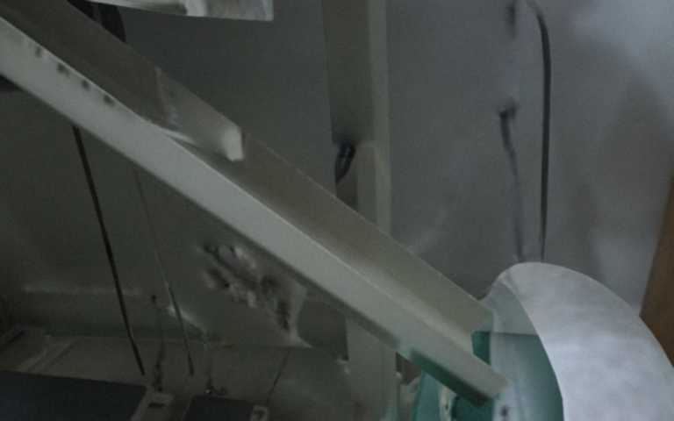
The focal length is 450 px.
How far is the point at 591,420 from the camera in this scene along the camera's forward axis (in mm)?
224

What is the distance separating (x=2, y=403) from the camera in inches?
25.17

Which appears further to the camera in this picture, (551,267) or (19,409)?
(19,409)

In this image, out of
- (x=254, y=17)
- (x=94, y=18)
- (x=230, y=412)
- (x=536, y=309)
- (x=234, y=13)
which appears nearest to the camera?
(x=234, y=13)

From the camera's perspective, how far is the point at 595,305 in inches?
11.22

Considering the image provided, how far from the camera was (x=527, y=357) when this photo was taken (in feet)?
1.461

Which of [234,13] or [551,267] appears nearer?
[234,13]

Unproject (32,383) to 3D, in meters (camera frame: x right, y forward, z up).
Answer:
(-0.450, 0.661, -0.256)

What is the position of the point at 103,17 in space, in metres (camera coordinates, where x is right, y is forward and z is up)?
(-0.259, 0.498, 0.214)

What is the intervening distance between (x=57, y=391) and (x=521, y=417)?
0.625 m

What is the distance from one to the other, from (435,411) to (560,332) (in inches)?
7.28

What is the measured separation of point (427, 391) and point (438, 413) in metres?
0.065

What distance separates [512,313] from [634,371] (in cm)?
19.5

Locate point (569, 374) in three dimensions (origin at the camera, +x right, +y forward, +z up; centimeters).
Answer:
(12.8, 24.8, -9.1)

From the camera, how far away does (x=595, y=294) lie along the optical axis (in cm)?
29.8

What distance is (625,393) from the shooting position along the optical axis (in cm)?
22.3

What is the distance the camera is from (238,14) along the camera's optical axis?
21.8cm

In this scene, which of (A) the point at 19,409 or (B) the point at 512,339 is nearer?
(B) the point at 512,339

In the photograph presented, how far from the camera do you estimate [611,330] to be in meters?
0.261

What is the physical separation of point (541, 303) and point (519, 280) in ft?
0.163

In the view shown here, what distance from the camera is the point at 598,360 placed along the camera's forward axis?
244 millimetres

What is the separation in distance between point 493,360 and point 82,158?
524 millimetres

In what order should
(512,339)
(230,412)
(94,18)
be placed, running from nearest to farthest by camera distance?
(512,339), (94,18), (230,412)
